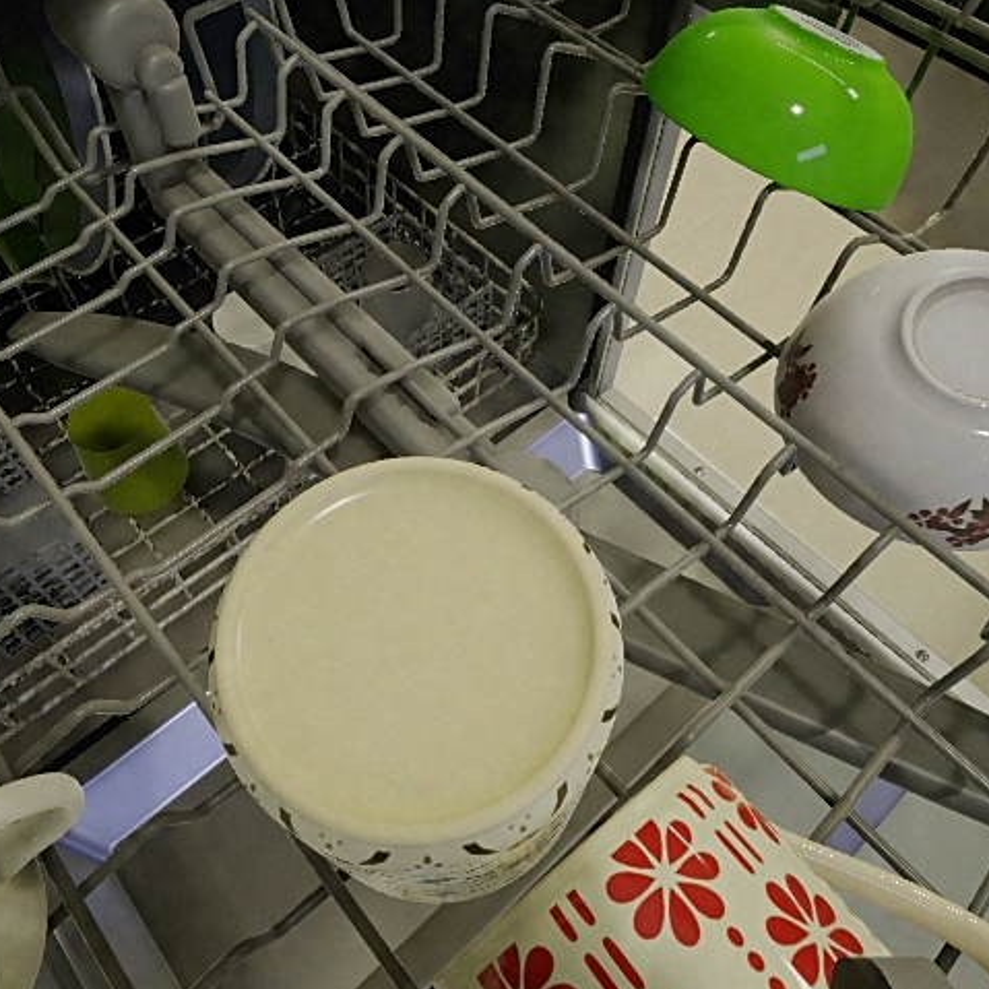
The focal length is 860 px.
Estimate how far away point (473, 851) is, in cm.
14.3
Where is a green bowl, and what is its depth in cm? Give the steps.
Position in the image: (767, 91)
Edge pixels: (671, 39), (910, 158)
Size in the image = √((910 - 671)² + (158 - 39)²) = 267 px
Real size ≈ 9.7 cm
Distance = focal length · real size / size in the image = 860 · 9.7 / 267 = 31.2 cm
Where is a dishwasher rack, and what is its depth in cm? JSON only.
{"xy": [75, 680], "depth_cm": 56.1}
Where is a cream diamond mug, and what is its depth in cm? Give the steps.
Position in the image: (401, 725)
Edge pixels: (321, 854), (509, 477)
Size in the image = √((509 - 321)² + (854 - 477)²) = 421 px
Real size ≈ 7.6 cm
Distance = focal length · real size / size in the image = 860 · 7.6 / 421 = 15.5 cm
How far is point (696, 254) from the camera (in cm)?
104.1
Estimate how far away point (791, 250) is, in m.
1.04
